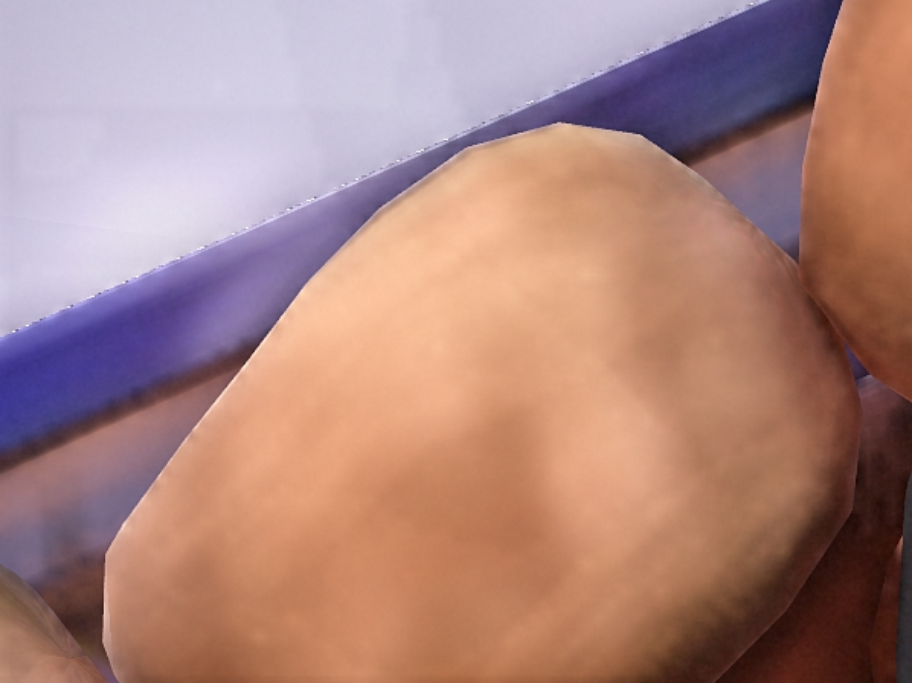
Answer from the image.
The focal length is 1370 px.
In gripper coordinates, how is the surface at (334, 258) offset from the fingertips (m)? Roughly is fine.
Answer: Looks like 0.01 m to the left, 0.02 m up and 0.01 m forward.
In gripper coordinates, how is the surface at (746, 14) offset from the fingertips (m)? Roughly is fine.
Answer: Looks like 0.02 m to the right, 0.03 m up and 0.02 m forward.
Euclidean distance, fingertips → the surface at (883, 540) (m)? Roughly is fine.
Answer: About 0.04 m straight-line.
